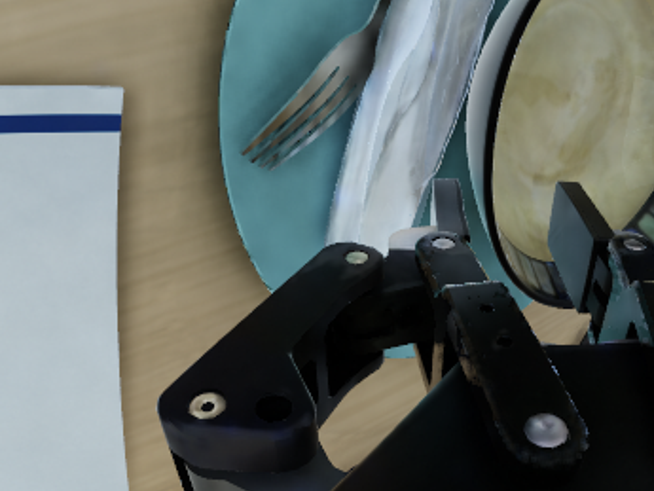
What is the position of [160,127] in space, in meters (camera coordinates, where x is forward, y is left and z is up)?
(0.203, 0.062, 0.043)

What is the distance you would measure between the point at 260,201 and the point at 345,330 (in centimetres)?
10.9

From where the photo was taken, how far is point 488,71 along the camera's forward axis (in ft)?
0.66

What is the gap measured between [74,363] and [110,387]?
2.1 centimetres

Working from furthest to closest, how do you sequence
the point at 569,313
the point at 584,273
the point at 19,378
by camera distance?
the point at 569,313
the point at 19,378
the point at 584,273

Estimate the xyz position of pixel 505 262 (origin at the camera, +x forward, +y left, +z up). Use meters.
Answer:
(0.230, -0.073, -0.007)

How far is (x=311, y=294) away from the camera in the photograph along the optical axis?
10.5 cm

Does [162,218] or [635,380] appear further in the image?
[162,218]

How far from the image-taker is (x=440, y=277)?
0.11 m

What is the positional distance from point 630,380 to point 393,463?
4.1 centimetres

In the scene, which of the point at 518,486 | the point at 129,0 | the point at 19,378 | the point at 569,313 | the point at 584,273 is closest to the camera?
the point at 518,486

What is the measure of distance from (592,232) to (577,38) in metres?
0.18

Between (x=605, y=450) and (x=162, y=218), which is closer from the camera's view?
(x=605, y=450)

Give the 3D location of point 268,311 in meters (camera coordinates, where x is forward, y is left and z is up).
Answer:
(0.100, 0.010, -0.012)

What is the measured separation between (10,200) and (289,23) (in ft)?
0.38

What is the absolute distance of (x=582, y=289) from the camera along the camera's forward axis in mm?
130

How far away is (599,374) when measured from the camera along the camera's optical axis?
84 mm

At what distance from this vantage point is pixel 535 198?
0.29 metres

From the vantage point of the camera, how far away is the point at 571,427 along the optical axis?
6.7cm

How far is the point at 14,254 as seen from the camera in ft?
0.62

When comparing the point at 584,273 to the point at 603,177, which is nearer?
the point at 584,273

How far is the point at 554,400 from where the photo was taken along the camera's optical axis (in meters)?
0.07
